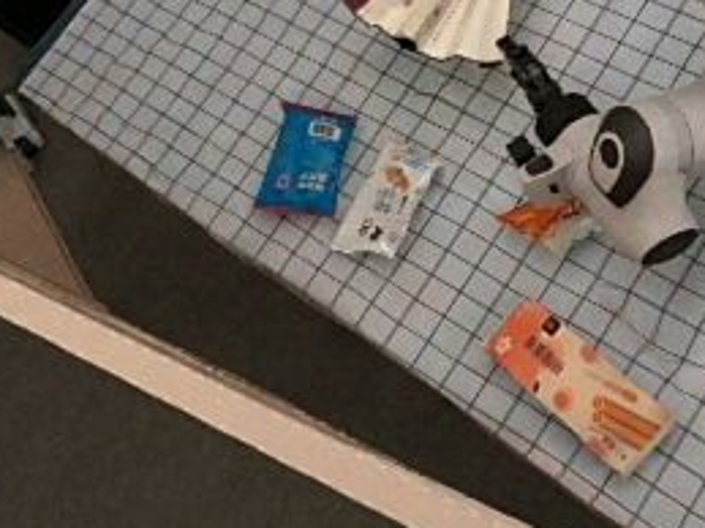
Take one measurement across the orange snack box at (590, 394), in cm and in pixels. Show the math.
Real span ~ 22.5 cm
Opposite edges: (506, 317), (650, 449)
Span in pixels = sqrt((650 - 506)**2 + (449 - 317)**2) = 195 px
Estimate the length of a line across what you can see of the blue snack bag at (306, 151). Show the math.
Real span ~ 15.6 cm
Opposite edges: (292, 214), (317, 109)
Span in pixels = sqrt((317 - 292)**2 + (214 - 109)**2) = 108 px
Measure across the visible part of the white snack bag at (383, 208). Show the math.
Real span ~ 15.1 cm
Opposite edges: (361, 249), (415, 152)
Span in pixels = sqrt((415 - 361)**2 + (249 - 152)**2) = 111 px
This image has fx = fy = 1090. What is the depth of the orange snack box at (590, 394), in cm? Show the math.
Distance = focal length * real span / span in pixels = 1090 * 22.5 / 195 = 125.8 cm
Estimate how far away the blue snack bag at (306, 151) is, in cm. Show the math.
Distance = focal length * real span / span in pixels = 1090 * 15.6 / 108 = 157.4 cm
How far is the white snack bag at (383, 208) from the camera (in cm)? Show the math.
Distance = focal length * real span / span in pixels = 1090 * 15.1 / 111 = 148.3 cm
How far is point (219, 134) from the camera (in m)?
1.636
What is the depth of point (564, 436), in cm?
130.3
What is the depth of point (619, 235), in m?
1.155
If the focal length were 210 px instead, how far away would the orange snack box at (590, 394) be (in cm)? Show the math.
Distance = focal length * real span / span in pixels = 210 * 22.5 / 195 = 24.2 cm
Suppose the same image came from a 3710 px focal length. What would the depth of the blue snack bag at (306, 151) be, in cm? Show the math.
Distance = focal length * real span / span in pixels = 3710 * 15.6 / 108 = 535.9 cm
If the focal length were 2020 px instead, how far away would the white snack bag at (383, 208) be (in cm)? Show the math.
Distance = focal length * real span / span in pixels = 2020 * 15.1 / 111 = 274.8 cm
